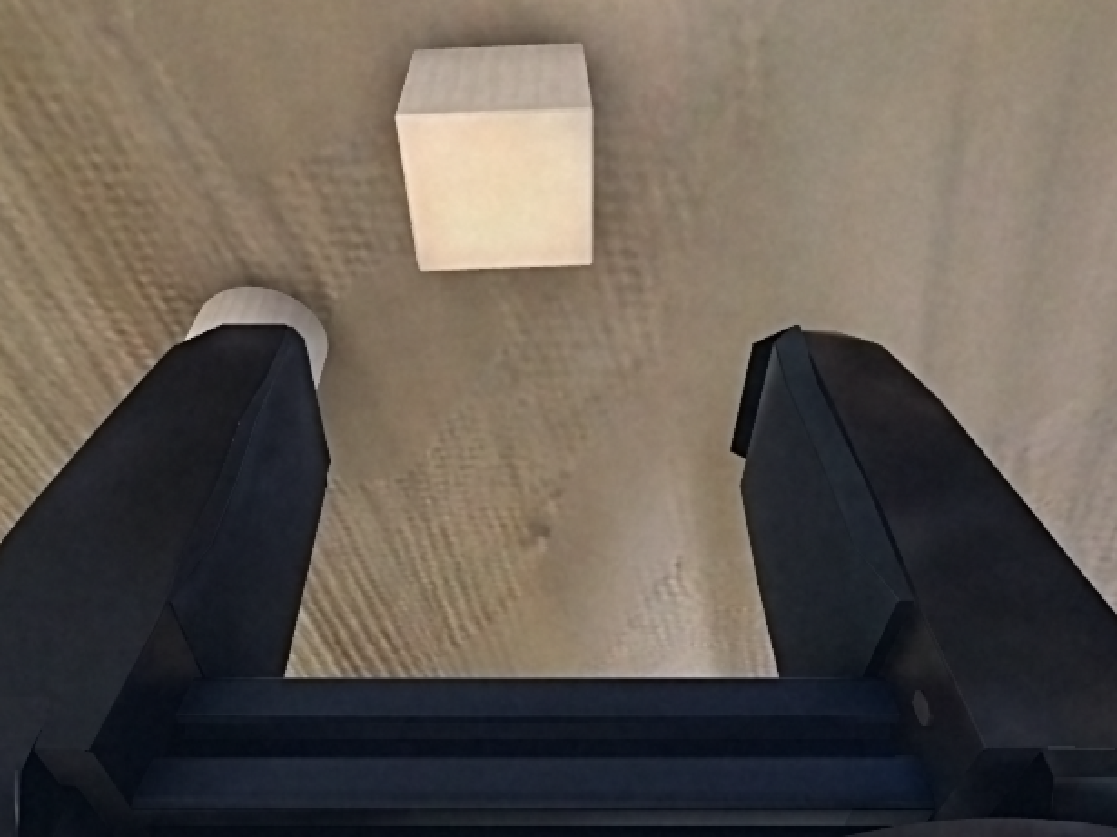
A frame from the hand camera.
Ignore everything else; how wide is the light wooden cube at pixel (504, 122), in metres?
Approximately 0.030 metres.

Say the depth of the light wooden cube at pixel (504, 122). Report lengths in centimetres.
Approximately 12.7 centimetres.

